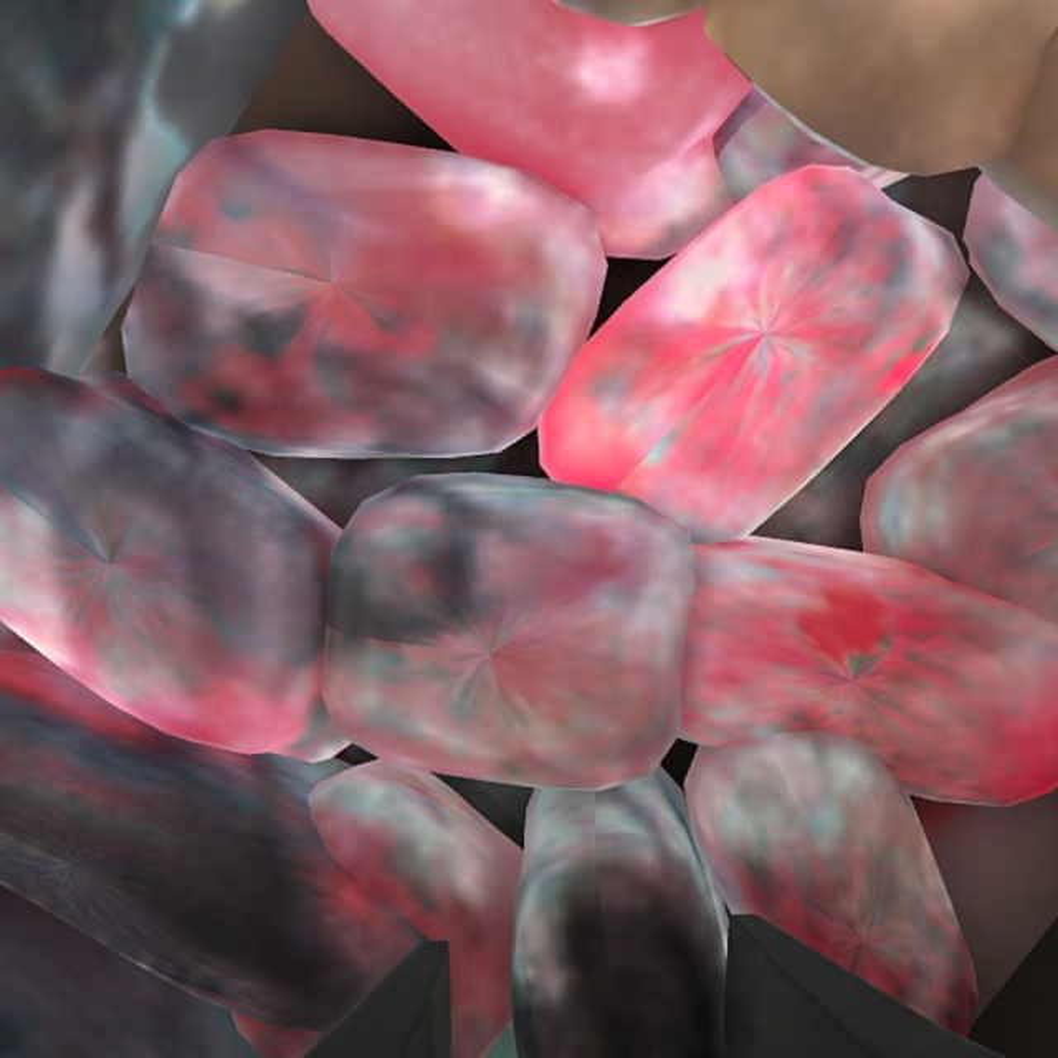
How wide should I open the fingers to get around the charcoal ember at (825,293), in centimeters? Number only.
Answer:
3.3
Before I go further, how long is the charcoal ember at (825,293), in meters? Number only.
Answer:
0.051
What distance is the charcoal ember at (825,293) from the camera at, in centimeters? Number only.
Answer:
11.9
